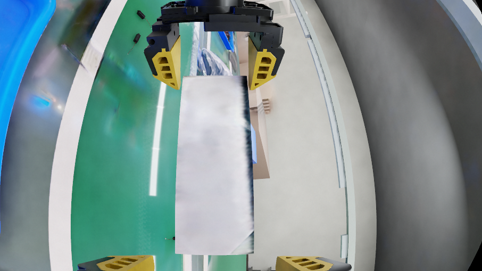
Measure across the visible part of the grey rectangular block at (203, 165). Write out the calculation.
Physical span ≈ 7.8 cm
Opposite edges: (176, 165), (252, 165)
Span in pixels = 252 - 176 = 76 px
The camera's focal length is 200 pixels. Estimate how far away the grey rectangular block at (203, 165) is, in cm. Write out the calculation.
Depth = focal length * physical span / span in pixels = 200 * 7.8 / 76 = 20.5 cm
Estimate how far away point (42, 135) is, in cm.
20.6
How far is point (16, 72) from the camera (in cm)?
14.2
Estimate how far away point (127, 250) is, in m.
0.318
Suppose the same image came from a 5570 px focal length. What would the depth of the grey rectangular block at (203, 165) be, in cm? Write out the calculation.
Depth = focal length * physical span / span in pixels = 5570 * 7.8 / 76 = 571.7 cm
